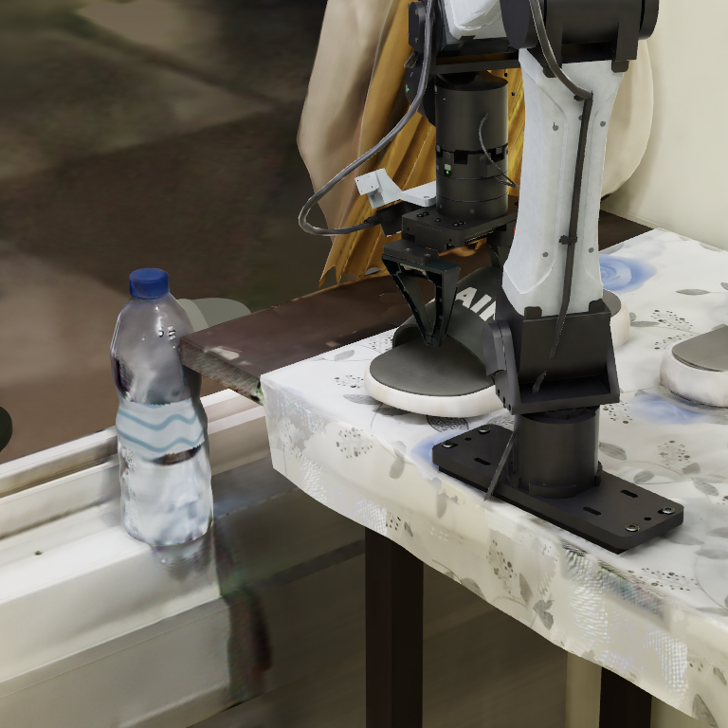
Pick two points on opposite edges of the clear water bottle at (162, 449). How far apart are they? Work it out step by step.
True span ~ 22.9 cm
Edges: (152, 299), (169, 544)
Apparent span = sqrt((169 - 152)**2 + (544 - 299)**2) = 246 px
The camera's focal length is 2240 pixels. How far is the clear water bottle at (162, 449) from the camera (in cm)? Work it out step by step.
Depth = focal length * true span / apparent span = 2240 * 22.9 / 246 = 208.5 cm
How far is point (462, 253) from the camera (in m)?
2.142
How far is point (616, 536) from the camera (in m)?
1.568
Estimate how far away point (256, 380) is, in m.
1.879
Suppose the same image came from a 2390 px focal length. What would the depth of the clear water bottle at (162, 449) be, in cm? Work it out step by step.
Depth = focal length * true span / apparent span = 2390 * 22.9 / 246 = 222.5 cm
